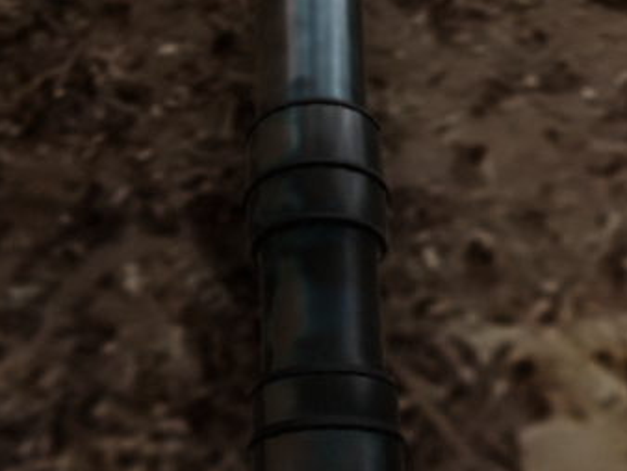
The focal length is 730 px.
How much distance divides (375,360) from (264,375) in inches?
0.99

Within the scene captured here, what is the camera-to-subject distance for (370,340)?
16.4 centimetres

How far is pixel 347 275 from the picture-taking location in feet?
0.558

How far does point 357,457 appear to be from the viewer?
14.3 centimetres

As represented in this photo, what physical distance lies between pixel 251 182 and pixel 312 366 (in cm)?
5.7

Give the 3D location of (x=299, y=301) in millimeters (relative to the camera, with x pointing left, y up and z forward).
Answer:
(3, -15, 166)

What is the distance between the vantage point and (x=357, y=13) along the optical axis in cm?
22.7

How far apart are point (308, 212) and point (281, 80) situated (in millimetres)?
48

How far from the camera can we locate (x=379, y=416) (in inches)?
5.94

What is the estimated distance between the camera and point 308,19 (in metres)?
0.216

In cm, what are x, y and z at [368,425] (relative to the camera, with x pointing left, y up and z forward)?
(-1.1, -3.9, 14.7)

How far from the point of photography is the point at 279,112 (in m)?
0.196

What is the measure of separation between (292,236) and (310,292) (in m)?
0.017

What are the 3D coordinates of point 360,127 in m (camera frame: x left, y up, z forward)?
(-0.012, 0.028, 0.195)

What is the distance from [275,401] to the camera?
6.00 inches

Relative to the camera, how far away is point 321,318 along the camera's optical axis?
6.39 inches
